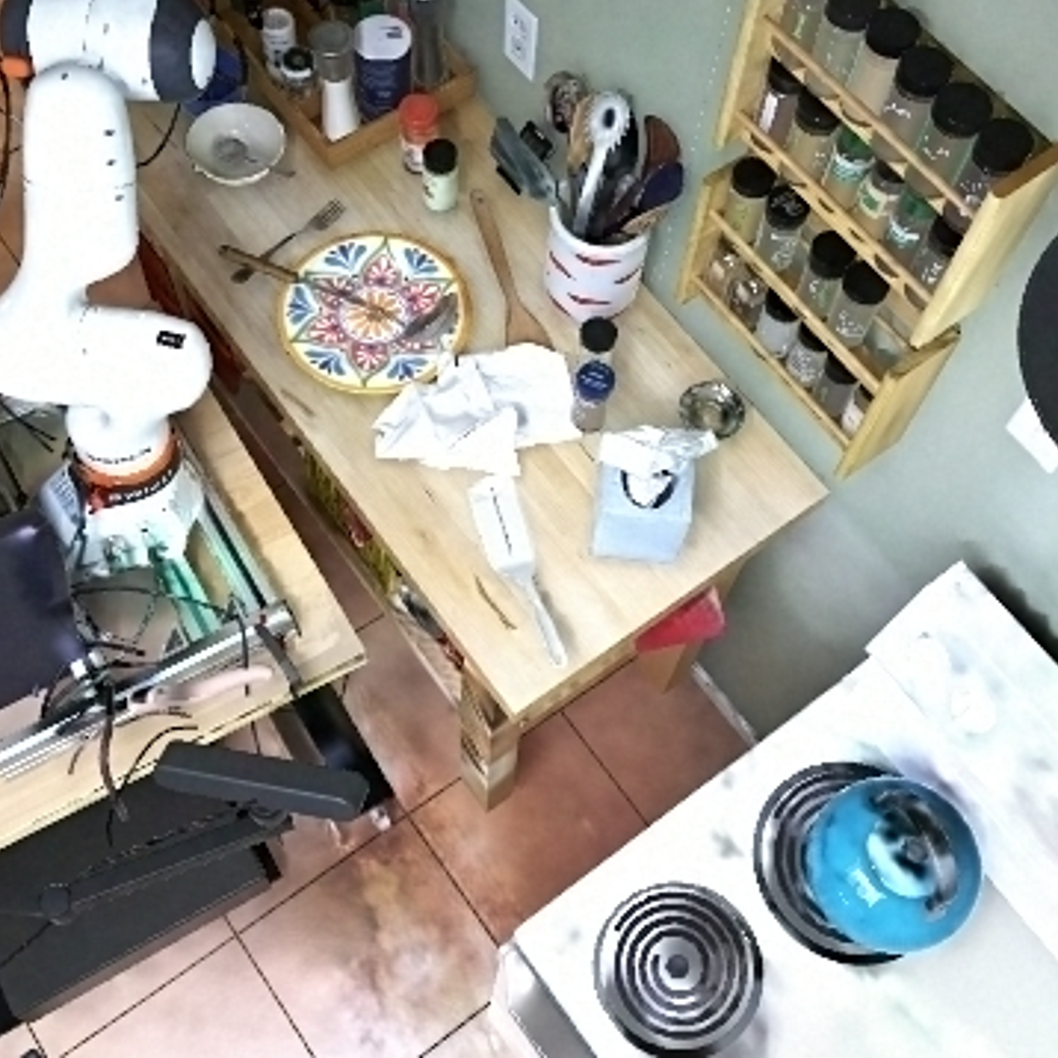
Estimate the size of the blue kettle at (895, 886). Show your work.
True span: about 19.5 cm
Edge pixels: (895, 777), (895, 954)
Span in pixels = 954 - 777 = 177 px
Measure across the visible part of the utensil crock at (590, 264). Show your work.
True span: about 12.7 cm
Edge pixels: (547, 254), (638, 277)
Span in pixels = sqrt((638 - 547)^2 + (277 - 254)^2) = 94 px
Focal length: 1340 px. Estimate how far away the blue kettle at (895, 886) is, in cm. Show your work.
Depth = focal length * true span / span in pixels = 1340 * 19.5 / 177 = 147.6 cm
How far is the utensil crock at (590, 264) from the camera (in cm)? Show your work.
Depth = focal length * true span / span in pixels = 1340 * 12.7 / 94 = 181.0 cm
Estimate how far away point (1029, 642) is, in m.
1.473
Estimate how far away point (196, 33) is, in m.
1.352
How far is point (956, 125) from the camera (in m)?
1.151
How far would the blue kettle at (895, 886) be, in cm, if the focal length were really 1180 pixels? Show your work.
Depth = focal length * true span / span in pixels = 1180 * 19.5 / 177 = 130.0 cm
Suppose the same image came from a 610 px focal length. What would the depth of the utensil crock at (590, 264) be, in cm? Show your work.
Depth = focal length * true span / span in pixels = 610 * 12.7 / 94 = 82.4 cm
